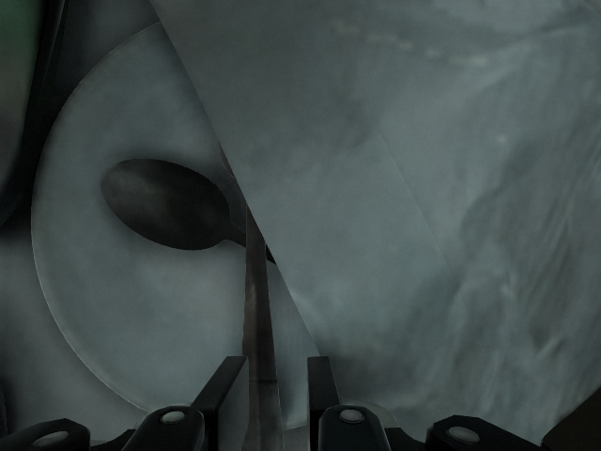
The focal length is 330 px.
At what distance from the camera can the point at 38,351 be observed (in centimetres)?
14.7

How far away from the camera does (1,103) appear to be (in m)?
0.11

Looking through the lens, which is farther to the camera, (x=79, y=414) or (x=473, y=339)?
(x=79, y=414)

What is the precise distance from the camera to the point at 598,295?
14.7 cm

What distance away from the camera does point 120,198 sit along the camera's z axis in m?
0.14

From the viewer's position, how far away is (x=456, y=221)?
116 millimetres

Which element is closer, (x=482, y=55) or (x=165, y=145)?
(x=482, y=55)

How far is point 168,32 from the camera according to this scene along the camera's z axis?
11.6cm

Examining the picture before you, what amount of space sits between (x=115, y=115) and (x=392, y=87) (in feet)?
0.36

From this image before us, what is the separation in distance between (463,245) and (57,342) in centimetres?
17.3

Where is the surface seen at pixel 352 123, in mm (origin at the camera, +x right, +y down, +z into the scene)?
(18, -36, 117)

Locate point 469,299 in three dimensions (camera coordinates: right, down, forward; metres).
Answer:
(0.059, 0.026, 0.116)

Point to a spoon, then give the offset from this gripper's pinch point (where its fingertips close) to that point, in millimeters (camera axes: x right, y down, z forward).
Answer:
[174,214], offset (-47, -56, 37)

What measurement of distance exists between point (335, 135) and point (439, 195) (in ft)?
0.14

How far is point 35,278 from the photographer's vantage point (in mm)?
148

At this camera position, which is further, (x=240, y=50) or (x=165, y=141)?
(x=165, y=141)

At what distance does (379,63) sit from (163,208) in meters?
0.10

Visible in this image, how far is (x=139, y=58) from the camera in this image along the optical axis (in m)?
0.14
